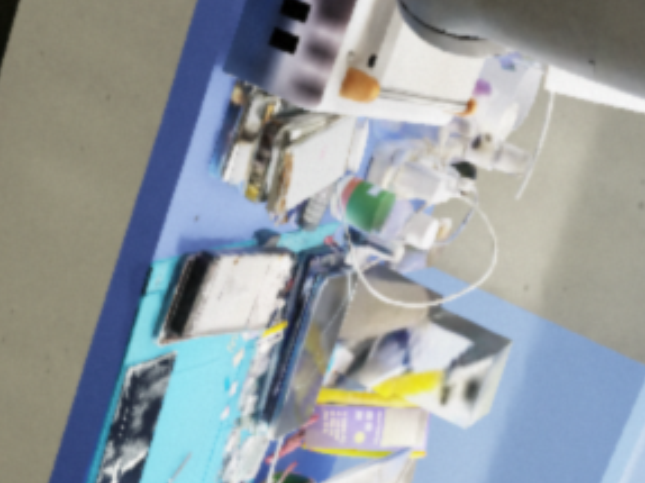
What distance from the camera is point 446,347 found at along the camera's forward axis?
130.9 centimetres

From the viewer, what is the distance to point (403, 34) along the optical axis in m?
0.908

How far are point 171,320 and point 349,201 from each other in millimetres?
277

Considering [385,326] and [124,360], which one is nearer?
[124,360]

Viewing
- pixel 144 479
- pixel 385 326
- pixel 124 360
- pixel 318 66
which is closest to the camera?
pixel 318 66

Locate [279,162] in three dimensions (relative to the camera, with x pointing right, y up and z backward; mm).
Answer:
(-34, 63, -993)

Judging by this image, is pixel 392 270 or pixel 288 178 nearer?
pixel 288 178

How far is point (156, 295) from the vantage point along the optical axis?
985 mm

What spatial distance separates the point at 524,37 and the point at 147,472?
61.6cm

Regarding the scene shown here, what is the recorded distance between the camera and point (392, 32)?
903mm

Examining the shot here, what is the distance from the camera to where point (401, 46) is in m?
0.913

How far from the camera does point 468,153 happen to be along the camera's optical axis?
1201mm

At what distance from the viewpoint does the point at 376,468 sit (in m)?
1.284

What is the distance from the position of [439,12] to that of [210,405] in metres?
0.593

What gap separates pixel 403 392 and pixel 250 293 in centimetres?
31.6

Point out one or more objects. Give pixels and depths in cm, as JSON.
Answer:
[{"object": "black phone back panel", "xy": [138, 403], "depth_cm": 102.3}]

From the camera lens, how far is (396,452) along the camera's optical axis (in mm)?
1340

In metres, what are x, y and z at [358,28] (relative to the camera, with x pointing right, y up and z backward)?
(0.026, 0.154, -0.892)
